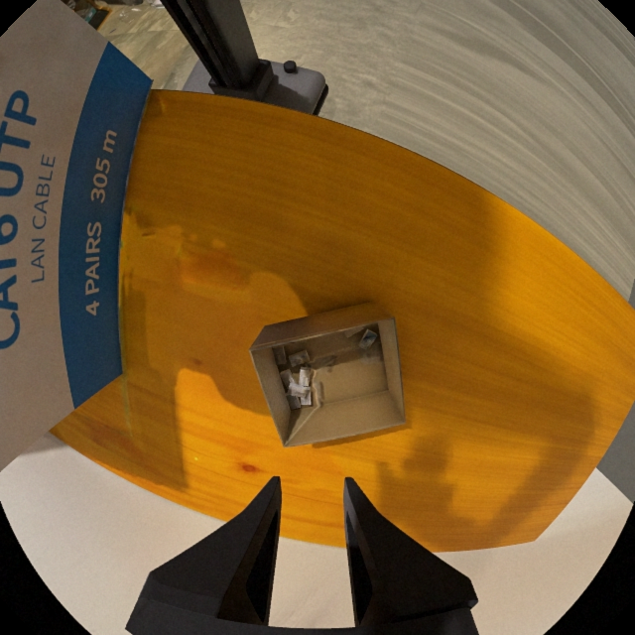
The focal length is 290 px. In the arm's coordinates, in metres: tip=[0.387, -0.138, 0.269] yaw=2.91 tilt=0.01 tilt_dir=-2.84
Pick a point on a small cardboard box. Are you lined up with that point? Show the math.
Small cardboard box: at (346, 409)
Going straight down, the gripper lands at: (314, 336)
Error right in the image: about 0.037 m
Error up in the image: about -0.082 m
Image right, in the arm's axes = (cos(yaw), sin(yaw)) = (cos(2.91), sin(2.91)) = (-0.973, 0.230)
Image up, in the arm's axes = (-sin(yaw), cos(yaw)) = (-0.230, -0.973)
Move = error right * image right + error up * image up = 0.037 * (-0.973, 0.230) + (-0.082) * (-0.230, -0.973) = (-0.017, 0.088) m
Goal = tip + move = (0.387, -0.138) + (-0.017, 0.088) = (0.370, -0.050) m
Length of the move = sqrt((-0.017)^2 + 0.088^2) = 0.090 m
Lined up (within 0.02 m)? 0.090 >= 0.02, so no
